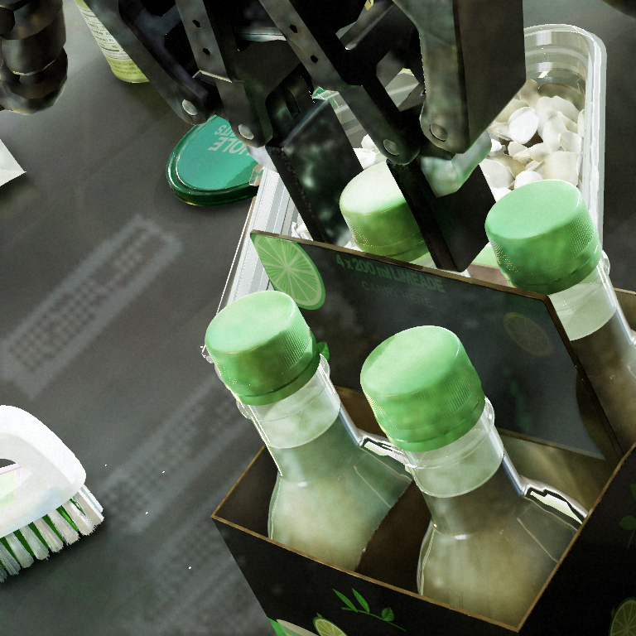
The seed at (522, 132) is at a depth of 0.704 m.
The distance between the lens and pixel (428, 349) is 0.424 m.
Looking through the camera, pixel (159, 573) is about 0.671 m away.
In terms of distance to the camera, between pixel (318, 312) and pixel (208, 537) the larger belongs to pixel (208, 537).
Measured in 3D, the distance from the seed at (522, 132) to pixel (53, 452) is 0.216 m.
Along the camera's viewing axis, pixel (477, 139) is 0.432 m out.
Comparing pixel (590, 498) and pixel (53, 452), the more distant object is pixel (53, 452).
